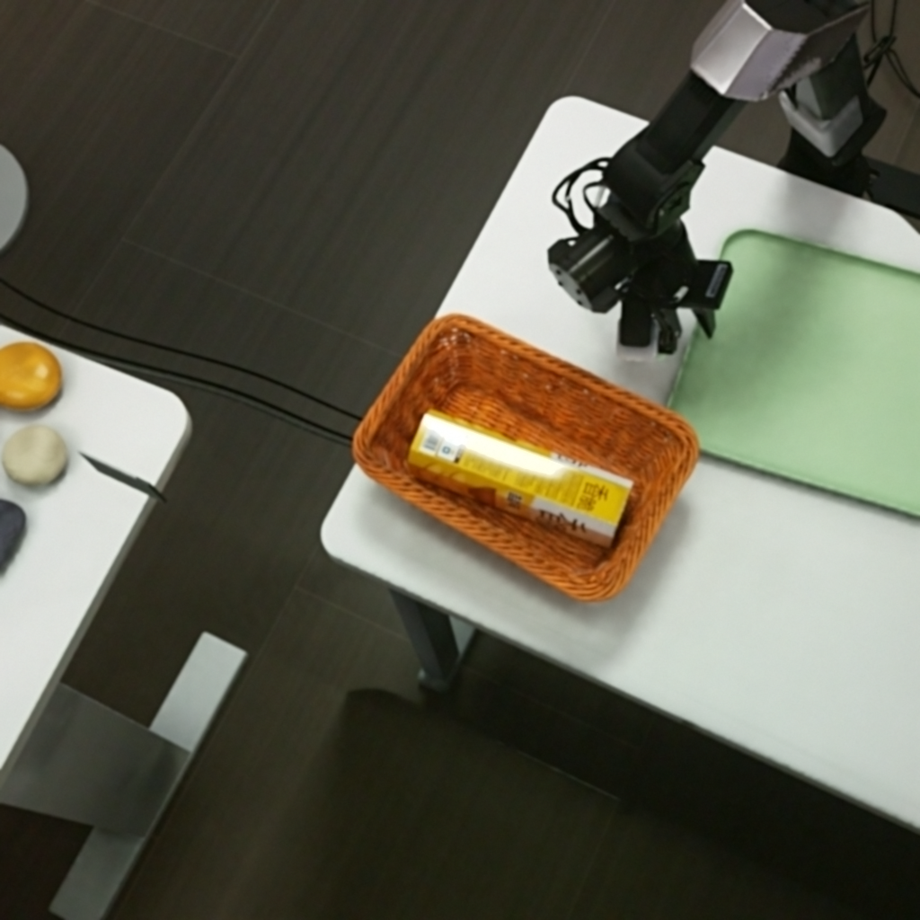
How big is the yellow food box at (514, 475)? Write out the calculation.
Real size ≈ 20.9 cm
Endpoints: (415, 439), (621, 515)
Size in pixels = √((621 − 415)² + (515 − 439)²) = 220 px
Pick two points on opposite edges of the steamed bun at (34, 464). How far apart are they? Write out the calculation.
Real size ≈ 6.3 cm
Endpoints: (34, 425), (34, 486)
Size in pixels = 486 − 425 = 61 px
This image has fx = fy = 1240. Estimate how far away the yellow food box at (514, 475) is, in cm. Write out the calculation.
Depth = focal length × real size ÷ size in pixels = 1240 × 20.9 ÷ 220 = 117.8 cm
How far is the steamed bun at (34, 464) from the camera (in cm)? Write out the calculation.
Depth = focal length × real size ÷ size in pixels = 1240 × 6.3 ÷ 61 = 128.1 cm
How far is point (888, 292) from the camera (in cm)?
129.9
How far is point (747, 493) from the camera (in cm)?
123.5
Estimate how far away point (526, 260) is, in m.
1.343
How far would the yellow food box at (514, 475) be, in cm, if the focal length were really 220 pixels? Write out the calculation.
Depth = focal length × real size ÷ size in pixels = 220 × 20.9 ÷ 220 = 20.9 cm
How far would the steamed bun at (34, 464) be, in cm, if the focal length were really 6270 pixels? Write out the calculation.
Depth = focal length × real size ÷ size in pixels = 6270 × 6.3 ÷ 61 = 647.6 cm
